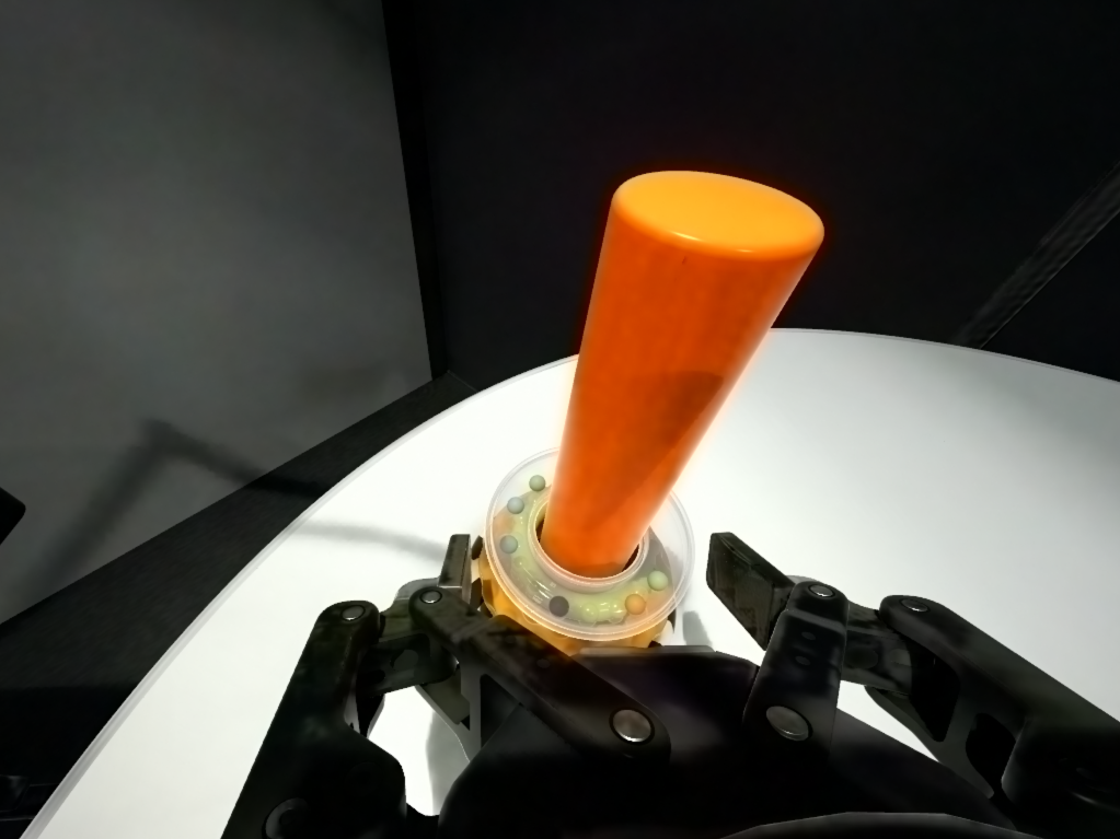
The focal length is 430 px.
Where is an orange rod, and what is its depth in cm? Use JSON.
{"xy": [674, 248], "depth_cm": 7.4}
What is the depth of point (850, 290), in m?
0.822
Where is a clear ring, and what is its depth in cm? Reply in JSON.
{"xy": [634, 608], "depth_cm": 14.5}
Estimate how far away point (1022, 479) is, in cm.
28.6
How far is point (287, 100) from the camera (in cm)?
109.0
